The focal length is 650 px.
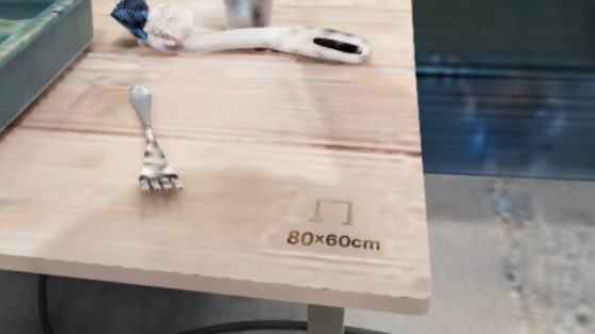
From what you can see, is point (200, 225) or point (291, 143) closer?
point (200, 225)

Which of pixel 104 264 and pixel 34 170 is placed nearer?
pixel 104 264

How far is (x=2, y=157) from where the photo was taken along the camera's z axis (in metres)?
0.475

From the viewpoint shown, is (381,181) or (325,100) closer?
(381,181)

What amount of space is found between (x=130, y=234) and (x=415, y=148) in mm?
219

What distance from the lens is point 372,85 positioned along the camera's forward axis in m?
0.579

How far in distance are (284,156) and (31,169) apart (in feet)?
0.611

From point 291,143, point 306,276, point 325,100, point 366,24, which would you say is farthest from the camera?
point 366,24

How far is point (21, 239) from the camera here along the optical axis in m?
0.396

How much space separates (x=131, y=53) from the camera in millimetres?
639

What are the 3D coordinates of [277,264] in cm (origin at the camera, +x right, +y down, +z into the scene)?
(-1.2, 5.7, 38.1)

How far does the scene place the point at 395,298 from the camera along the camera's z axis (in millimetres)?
362

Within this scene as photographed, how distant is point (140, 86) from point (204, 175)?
153 mm

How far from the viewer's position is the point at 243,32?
63.2cm

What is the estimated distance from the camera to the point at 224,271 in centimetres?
37.5

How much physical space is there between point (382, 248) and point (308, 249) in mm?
45

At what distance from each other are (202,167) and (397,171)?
14.0 cm

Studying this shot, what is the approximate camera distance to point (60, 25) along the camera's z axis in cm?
56.8

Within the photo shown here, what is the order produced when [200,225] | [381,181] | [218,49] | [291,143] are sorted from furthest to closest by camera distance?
[218,49]
[291,143]
[381,181]
[200,225]

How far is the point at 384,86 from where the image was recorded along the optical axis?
0.577 meters

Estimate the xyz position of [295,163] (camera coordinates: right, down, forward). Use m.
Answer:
(-0.002, -0.002, 0.471)

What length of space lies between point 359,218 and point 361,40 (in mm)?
253

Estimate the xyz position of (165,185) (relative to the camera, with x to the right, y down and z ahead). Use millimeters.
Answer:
(-88, 12, 427)
